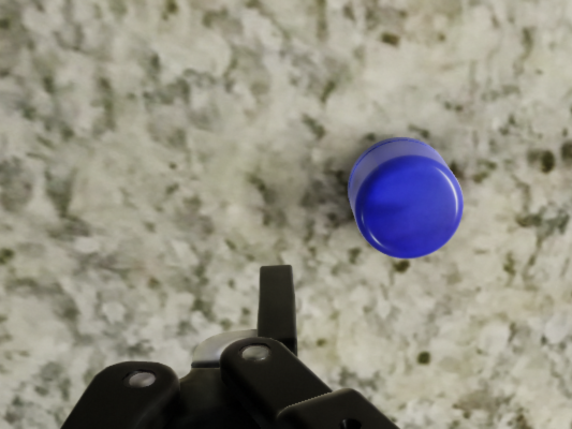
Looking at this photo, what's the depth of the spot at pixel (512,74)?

About 0.210 metres from the camera.

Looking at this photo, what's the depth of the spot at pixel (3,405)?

About 0.246 metres from the camera.

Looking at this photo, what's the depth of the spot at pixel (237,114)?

About 0.214 metres from the camera.

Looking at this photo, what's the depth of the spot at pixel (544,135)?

About 0.216 metres from the camera.

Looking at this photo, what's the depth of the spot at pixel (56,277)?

About 0.231 metres from the camera.

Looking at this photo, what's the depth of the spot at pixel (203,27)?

About 0.206 metres from the camera.

